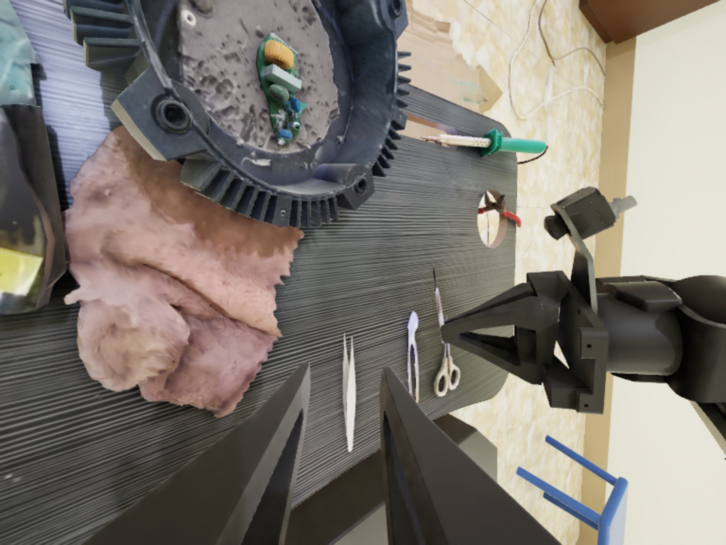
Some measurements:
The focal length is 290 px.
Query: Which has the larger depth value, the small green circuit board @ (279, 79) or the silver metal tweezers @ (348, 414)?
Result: It's the silver metal tweezers.
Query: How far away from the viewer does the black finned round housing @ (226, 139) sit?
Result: 6.5 inches or so.
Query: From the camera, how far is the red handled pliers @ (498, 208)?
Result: Around 15.8 inches.
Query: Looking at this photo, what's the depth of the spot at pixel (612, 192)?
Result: That's 57.9 inches.
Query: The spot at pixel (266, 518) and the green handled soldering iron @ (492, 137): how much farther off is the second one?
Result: Around 10.8 inches deeper.
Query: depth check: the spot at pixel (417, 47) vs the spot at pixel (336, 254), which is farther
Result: Probably the spot at pixel (417, 47).
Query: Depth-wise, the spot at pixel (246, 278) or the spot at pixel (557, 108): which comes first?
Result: The spot at pixel (246, 278) is in front.
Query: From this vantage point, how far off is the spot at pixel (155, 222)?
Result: Estimated at 6.3 inches.
